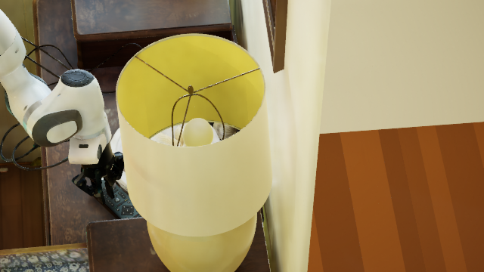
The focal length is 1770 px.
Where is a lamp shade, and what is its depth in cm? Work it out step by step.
Position in the image: (224, 201)
Edge pixels: (186, 34), (202, 236)
Size in the image = √((202 − 186)² + (236 − 34)²) = 203 px
Actual size ≈ 39.3 cm
Distance = focal length × actual size / size in the image = 1770 × 39.3 / 203 = 342.7 cm
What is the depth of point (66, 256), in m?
3.854
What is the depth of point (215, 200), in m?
3.372
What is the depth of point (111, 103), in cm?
419.1
